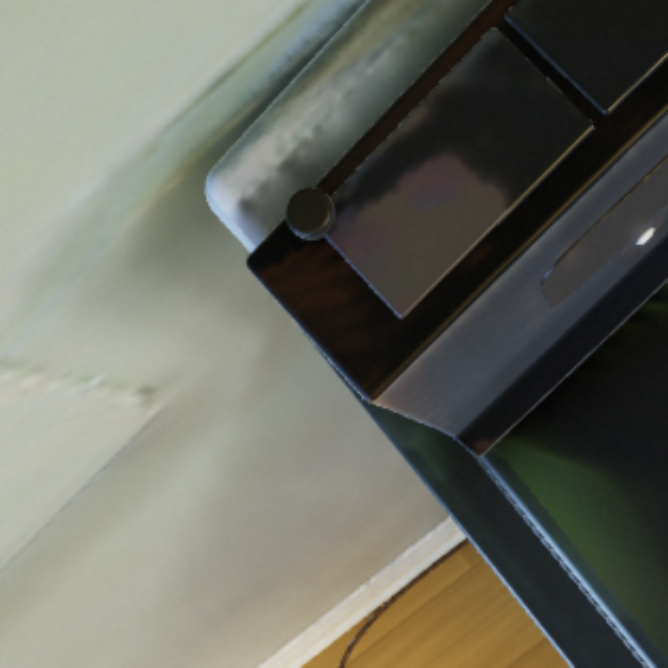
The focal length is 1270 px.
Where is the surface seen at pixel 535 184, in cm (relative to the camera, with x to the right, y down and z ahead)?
(3.1, -2.3, 19.9)

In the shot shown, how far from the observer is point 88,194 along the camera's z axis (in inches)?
8.69

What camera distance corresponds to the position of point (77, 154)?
0.679 feet

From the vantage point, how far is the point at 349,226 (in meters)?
0.207

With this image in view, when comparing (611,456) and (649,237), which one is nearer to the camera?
(649,237)

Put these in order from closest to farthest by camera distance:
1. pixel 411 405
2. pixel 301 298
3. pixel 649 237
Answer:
pixel 301 298, pixel 411 405, pixel 649 237

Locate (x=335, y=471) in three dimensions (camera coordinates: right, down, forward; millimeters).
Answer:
(0, 69, 636)

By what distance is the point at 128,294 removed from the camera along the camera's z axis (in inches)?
10.61

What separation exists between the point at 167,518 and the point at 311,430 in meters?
0.074

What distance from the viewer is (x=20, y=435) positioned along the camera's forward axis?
0.296 meters

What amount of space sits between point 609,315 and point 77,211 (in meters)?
0.136

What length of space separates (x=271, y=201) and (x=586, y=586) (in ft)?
0.453

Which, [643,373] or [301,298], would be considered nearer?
[301,298]

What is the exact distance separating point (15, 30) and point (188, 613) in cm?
58.3

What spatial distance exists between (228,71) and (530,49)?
51 mm

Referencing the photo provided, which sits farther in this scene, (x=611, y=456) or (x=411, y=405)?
(x=611, y=456)

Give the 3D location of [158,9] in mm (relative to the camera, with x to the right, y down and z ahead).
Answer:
(-26, -47, 189)

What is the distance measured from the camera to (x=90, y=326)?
10.62 inches

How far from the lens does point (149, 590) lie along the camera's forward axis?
575 millimetres

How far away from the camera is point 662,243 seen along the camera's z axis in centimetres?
29.4

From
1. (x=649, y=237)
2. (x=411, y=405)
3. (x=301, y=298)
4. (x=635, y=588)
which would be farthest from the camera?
(x=635, y=588)

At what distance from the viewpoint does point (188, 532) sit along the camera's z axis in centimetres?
52.3

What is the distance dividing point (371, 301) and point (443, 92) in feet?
0.114
